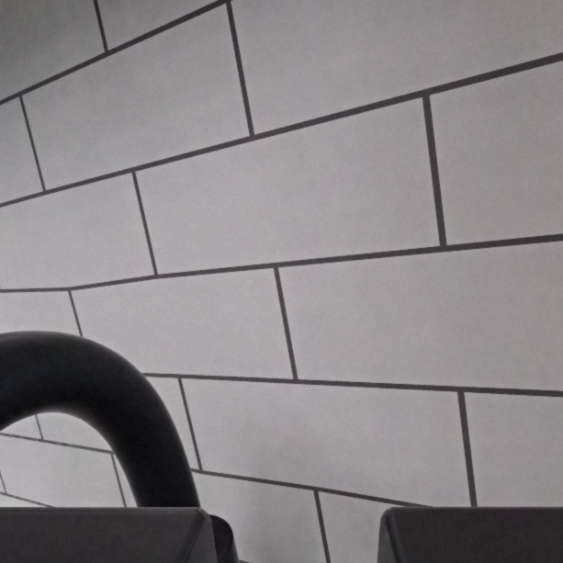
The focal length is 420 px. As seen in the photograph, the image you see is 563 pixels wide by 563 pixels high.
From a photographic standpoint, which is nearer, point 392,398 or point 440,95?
point 440,95

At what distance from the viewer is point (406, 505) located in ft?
0.39

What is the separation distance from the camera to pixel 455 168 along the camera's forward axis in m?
0.09

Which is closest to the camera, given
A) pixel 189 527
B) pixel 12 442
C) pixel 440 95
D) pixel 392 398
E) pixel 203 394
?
pixel 189 527

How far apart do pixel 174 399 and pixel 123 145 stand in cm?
9.1

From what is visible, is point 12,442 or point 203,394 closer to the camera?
point 203,394

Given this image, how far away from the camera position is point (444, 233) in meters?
0.10

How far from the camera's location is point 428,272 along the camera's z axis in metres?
0.10

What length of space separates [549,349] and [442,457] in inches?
1.64

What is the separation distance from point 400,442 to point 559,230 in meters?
0.07

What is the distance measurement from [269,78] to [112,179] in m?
0.07

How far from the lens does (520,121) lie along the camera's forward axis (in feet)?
0.28

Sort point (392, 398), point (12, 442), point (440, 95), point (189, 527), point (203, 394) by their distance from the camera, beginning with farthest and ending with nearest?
point (12, 442)
point (203, 394)
point (392, 398)
point (440, 95)
point (189, 527)

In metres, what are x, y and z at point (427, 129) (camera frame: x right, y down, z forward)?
(0.035, -0.036, 0.094)

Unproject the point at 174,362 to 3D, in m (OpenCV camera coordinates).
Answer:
(-0.037, 0.028, 0.156)

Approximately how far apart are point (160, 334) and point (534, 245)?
123 mm

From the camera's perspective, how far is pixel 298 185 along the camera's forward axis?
0.11 m

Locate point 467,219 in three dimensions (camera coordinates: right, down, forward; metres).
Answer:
(0.044, -0.015, 0.094)

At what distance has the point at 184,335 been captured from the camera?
0.15m

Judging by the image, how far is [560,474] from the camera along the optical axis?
96mm

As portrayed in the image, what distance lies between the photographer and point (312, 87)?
0.11m

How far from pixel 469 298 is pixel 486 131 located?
0.04 meters
